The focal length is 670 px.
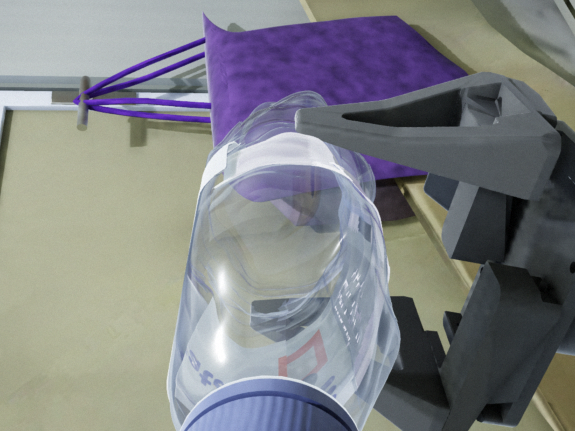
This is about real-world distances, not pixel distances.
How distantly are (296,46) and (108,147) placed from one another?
1.149 feet

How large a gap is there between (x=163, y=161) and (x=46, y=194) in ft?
0.622

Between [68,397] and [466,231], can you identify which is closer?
[466,231]

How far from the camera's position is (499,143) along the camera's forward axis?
0.645 feet

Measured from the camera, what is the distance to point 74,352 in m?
0.883

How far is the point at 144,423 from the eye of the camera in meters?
0.839

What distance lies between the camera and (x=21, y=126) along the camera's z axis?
1102 millimetres

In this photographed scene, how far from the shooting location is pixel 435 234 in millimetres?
937

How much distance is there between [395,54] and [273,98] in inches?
9.76

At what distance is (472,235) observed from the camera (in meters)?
0.262

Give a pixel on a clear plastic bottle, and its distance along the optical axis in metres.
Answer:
(284,188), 0.140 metres

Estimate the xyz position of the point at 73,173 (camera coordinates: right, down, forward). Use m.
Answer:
(-0.339, -0.066, 1.059)

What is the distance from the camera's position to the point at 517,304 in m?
0.219

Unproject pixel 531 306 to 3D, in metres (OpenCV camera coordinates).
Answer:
(0.079, 0.030, 0.219)

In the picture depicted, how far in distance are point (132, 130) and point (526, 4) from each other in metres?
0.909

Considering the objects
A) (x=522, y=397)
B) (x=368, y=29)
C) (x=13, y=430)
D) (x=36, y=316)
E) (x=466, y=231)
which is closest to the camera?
(x=522, y=397)

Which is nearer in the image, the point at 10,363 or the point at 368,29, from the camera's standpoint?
the point at 10,363

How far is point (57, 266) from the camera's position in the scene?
95.6 centimetres
